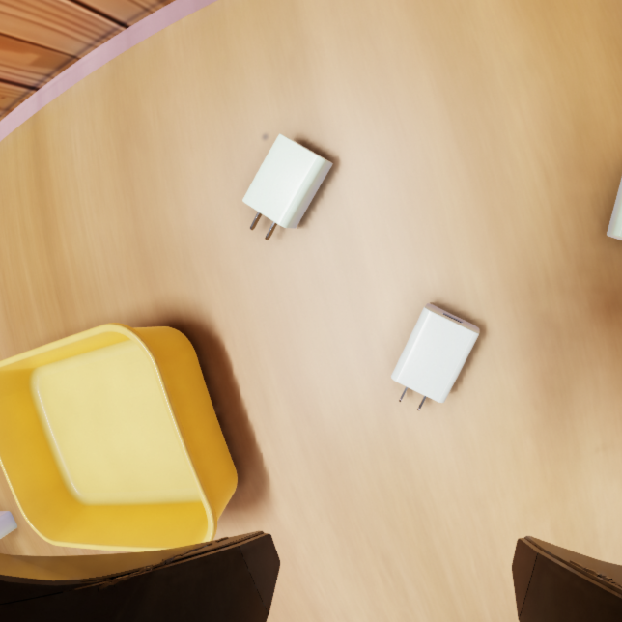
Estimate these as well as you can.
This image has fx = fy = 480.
Input: Camera-wise, the yellow storage bin at pixel (75, 473) or pixel (306, 420), which is closer? Answer in a sentence.
Output: That's pixel (306, 420).
Input: Check whether the distance from the camera to pixel (273, 496) is below 20 cm. (Y/N)
Output: N.
Input: Give the depth of pixel (473, 0) relative to the camera. Answer in a sentence.
Output: The camera is 25.2 cm from pixel (473, 0).
